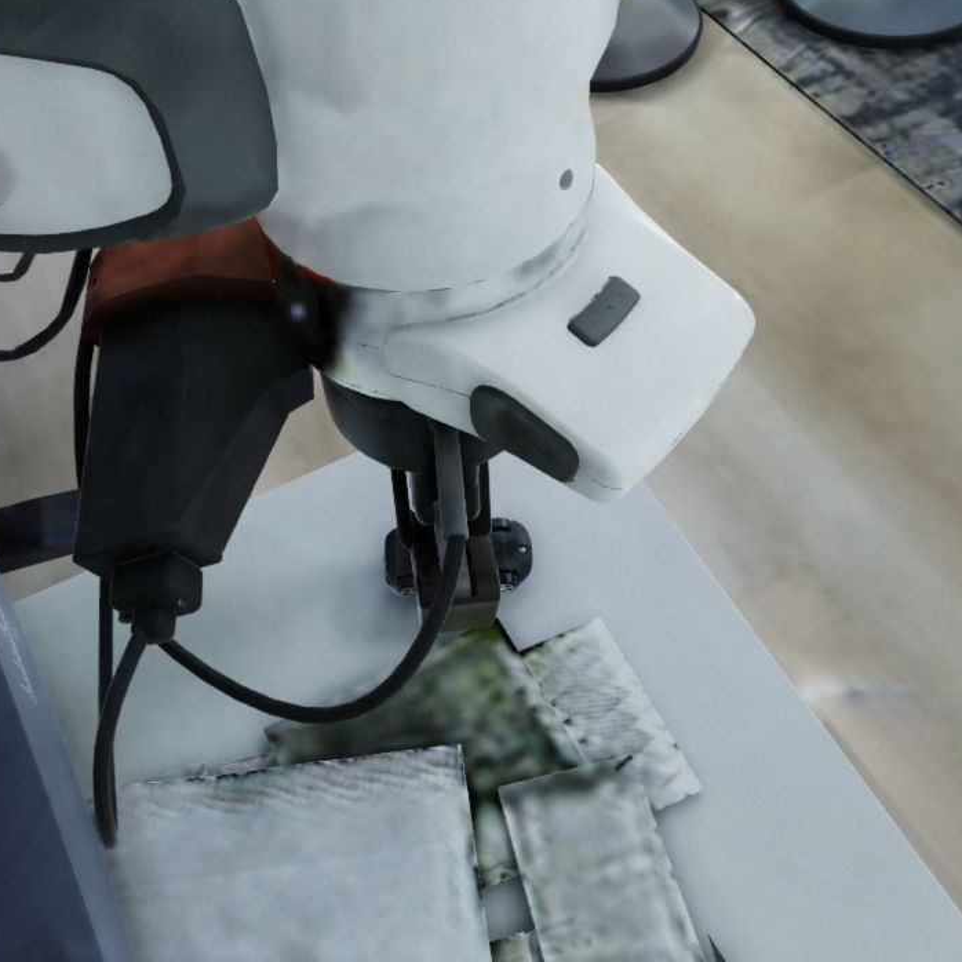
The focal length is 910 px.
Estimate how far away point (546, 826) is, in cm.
37.2
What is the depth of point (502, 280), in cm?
21.1
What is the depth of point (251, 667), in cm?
43.1
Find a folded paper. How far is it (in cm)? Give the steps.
Position in the image: (594, 815)
Endpoints: (526, 894), (667, 856)
Size in pixels = sqrt((667 - 526)^2 + (894 - 856)^2) = 146 px
Actual size ≈ 5.8 cm
Depth = focal length * actual size / size in pixels = 910 * 5.8 / 146 = 36.2 cm
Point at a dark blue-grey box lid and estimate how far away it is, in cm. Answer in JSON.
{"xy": [0, 860], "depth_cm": 33.3}
